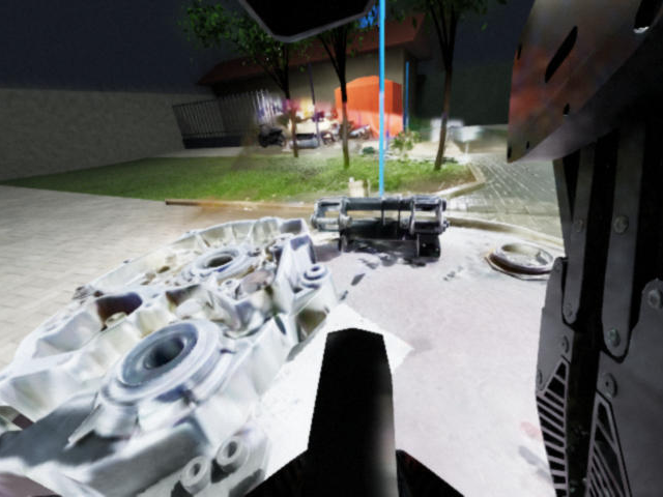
Please report the distance between the lens and the aluminium crankcase located at (139, 363).
151 millimetres

Please report the distance between the lens and the engine mount bracket located at (429, 230).
338 millimetres

Please report the distance between the lens and pixel (347, 340).
106 millimetres

Please report the distance between the lens and the drum bung flange located at (514, 270).
267 millimetres

Please report the distance between the lens and pixel (268, 2).
107 millimetres

Please report the distance between the lens and pixel (135, 323).
184 millimetres

Quick one: depth of pixel (210, 359)?
148 millimetres

Distance of pixel (77, 496) from the lens?
129 millimetres

